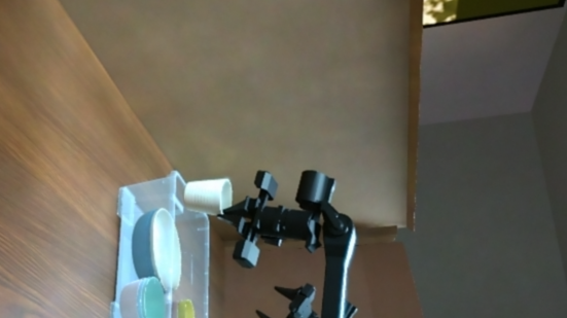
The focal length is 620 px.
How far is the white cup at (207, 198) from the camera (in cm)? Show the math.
Physical size ≈ 6.7 cm
Edges: (207, 180), (207, 213)
Size in the image = 213 − 180 = 33 px
Depth = focal length × physical size / size in the image = 620 × 6.7 / 33 = 125.9 cm
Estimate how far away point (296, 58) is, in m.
1.36
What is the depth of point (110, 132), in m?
1.39
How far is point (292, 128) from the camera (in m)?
1.61
